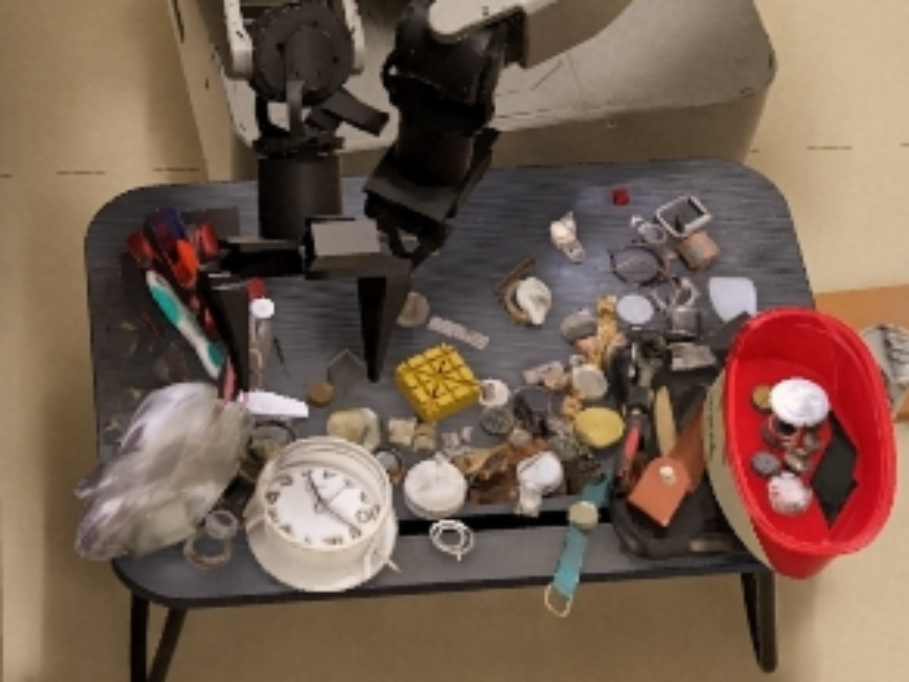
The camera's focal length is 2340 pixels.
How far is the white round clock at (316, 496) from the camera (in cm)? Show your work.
Physical span ≈ 11.9 cm
Edges: (307, 439), (332, 591)
Apparent span = √((332 − 307)² + (591 − 439)²) = 154 px
Distance = focal length × physical span ÷ apparent span = 2340 × 11.9 ÷ 154 = 180.8 cm
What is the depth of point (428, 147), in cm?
170.3
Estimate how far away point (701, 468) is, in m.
1.835
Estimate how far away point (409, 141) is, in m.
1.710
